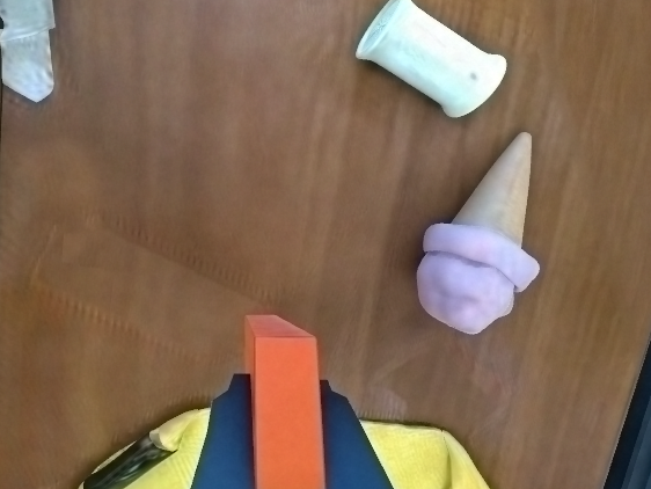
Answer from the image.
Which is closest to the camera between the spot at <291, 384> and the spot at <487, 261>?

spot at <291, 384>

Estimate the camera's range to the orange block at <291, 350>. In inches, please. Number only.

3.3

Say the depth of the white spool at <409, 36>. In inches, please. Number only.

5.6

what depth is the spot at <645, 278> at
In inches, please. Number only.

9.5

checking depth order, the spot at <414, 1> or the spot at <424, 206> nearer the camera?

spot at <414, 1>

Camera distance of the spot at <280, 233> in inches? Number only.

7.3

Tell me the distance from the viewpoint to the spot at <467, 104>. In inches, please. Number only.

6.3

